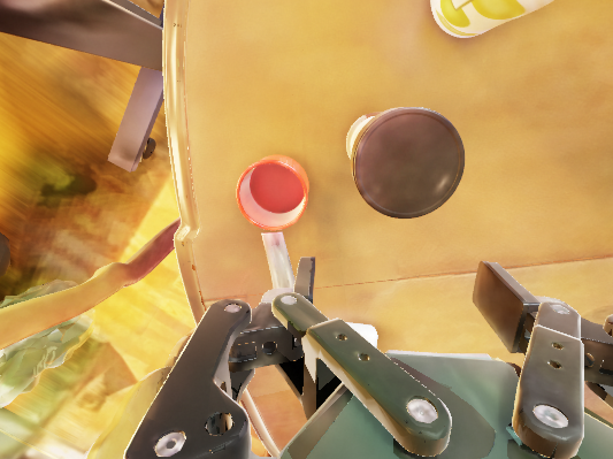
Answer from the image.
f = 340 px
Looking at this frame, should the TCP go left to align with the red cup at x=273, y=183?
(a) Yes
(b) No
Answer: a
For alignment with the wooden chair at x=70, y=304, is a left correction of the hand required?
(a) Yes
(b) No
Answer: a
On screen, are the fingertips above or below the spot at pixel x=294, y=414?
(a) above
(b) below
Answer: a
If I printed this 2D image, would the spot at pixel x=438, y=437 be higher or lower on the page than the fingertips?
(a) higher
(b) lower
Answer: b
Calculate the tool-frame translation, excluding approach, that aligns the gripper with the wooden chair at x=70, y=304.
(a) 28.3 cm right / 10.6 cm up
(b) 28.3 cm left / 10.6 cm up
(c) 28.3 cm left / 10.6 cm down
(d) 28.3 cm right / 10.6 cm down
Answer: c
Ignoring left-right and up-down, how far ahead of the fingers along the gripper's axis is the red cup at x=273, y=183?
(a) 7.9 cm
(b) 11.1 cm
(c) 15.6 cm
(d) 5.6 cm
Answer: b
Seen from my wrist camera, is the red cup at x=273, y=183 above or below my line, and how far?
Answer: 1.9 cm up
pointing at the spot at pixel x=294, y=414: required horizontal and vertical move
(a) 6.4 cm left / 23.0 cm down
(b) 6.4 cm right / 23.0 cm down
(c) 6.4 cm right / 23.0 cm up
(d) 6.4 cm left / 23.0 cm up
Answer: a
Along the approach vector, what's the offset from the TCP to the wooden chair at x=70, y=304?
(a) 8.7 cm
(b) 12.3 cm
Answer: b
